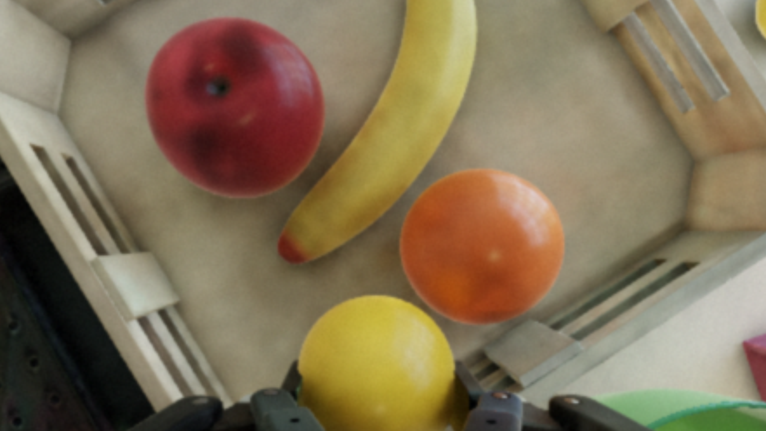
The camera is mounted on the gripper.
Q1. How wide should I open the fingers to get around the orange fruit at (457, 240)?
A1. Roughly 66 mm.

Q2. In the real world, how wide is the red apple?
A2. Roughly 70 mm.

